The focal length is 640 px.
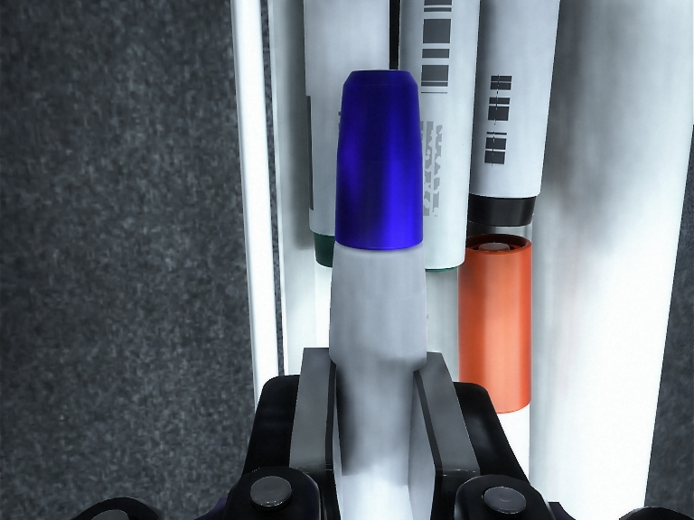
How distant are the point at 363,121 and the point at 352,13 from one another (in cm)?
3.4

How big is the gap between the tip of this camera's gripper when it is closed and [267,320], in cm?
68.4

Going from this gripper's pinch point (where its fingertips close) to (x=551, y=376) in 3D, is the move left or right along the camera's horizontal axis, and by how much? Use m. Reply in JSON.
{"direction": "right", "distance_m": 0.049}

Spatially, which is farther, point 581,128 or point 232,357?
point 232,357

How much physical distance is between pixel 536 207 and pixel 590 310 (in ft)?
0.10

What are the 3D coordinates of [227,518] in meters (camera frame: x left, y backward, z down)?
(0.014, -0.076, 0.030)

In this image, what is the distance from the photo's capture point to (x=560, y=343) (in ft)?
0.54

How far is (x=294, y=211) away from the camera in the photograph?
144 millimetres

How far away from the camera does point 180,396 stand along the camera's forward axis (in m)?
0.97

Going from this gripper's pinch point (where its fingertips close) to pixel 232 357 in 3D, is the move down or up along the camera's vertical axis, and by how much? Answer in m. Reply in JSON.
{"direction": "down", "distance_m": 0.123}

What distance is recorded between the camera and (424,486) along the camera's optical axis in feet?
0.32

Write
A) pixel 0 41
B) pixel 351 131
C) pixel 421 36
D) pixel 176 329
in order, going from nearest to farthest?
pixel 351 131, pixel 421 36, pixel 0 41, pixel 176 329

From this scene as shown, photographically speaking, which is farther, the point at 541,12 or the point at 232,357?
the point at 232,357

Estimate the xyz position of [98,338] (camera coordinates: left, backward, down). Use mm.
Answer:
(354, -914, 111)

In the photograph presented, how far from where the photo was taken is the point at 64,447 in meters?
0.94

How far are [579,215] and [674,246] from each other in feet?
0.07

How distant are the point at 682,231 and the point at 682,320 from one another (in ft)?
0.58

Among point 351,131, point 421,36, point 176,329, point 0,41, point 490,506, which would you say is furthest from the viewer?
point 176,329

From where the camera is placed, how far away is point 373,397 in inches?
4.33

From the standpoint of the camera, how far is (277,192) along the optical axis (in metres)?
0.14

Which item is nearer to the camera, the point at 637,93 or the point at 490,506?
the point at 490,506

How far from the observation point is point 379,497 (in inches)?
4.53

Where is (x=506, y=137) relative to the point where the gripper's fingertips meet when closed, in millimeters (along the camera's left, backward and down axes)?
(-29, -14, -51)

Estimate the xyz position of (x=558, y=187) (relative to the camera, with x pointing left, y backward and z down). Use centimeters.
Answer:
(-5.3, -16.1, -1.8)

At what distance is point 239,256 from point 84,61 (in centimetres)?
32.9

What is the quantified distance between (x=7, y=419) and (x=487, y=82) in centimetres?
95.9

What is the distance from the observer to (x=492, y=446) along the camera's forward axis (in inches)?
3.91
